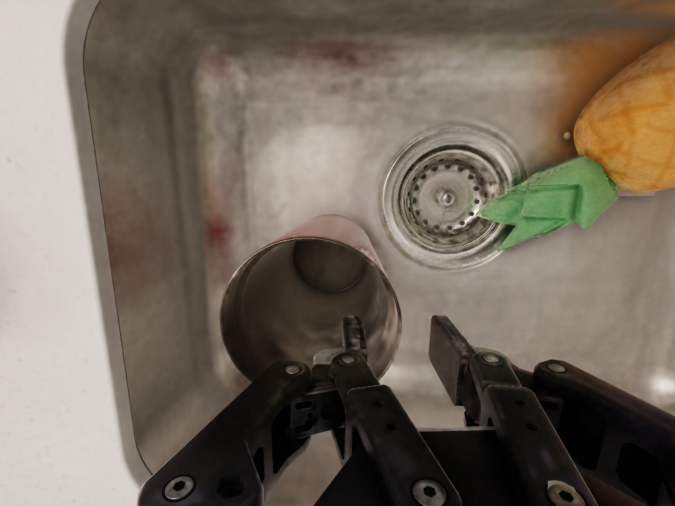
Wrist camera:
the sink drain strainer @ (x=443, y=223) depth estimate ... 13.1 in
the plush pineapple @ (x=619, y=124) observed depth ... 8.8 in
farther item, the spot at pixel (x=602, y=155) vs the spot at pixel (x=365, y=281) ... the spot at pixel (x=365, y=281)
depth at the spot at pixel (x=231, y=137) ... 11.7 in
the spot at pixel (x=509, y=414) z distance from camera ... 3.6 in
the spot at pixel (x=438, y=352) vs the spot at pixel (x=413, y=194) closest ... the spot at pixel (x=438, y=352)
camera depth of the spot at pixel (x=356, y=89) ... 11.1 in
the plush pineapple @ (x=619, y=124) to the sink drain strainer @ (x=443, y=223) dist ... 5.5 in
